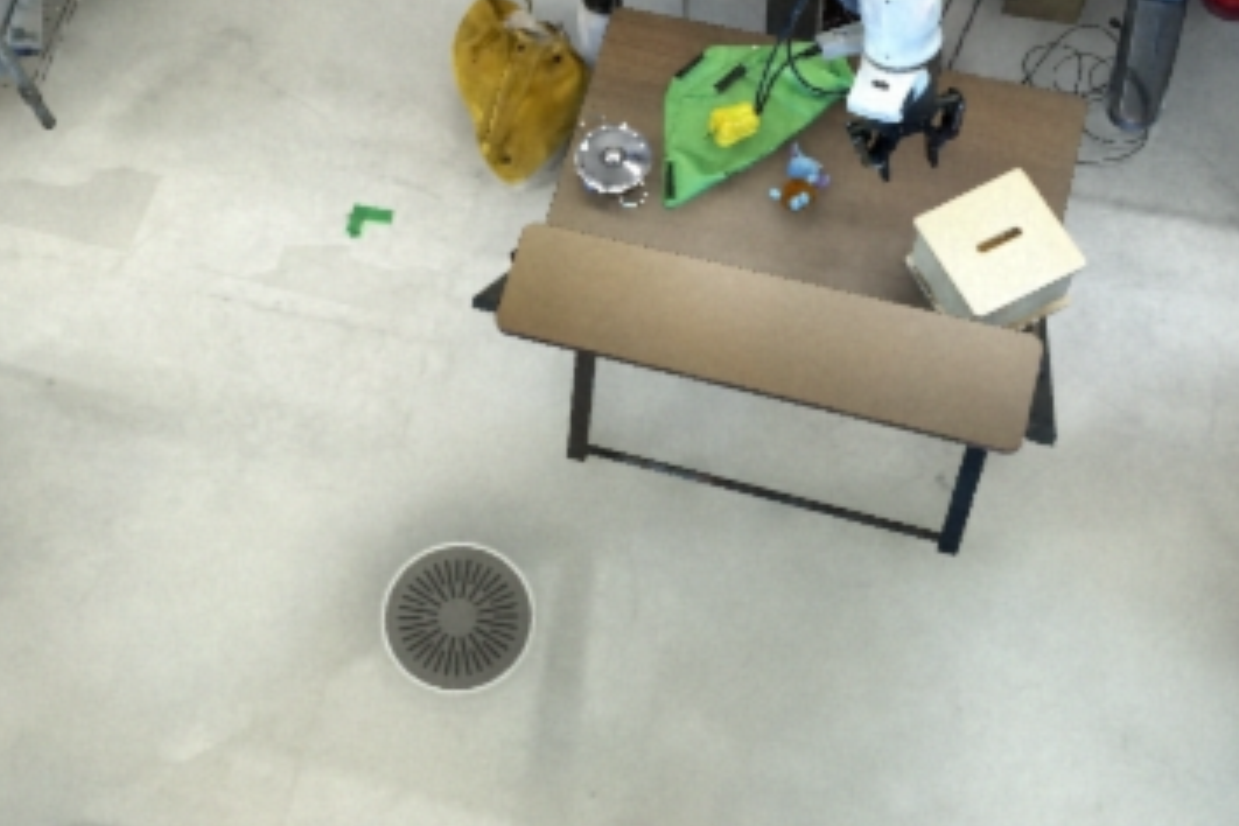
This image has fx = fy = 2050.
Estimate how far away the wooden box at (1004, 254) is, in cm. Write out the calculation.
True span ≈ 18.1 cm
Edge pixels: (927, 293), (1060, 227)
Span in pixels = √((1060 − 927)² + (293 − 227)²) = 148 px
Depth = focal length × true span ÷ span in pixels = 2050 × 18.1 ÷ 148 = 250.7 cm
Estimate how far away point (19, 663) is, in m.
3.308
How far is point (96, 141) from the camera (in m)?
3.656
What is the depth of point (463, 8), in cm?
364.1
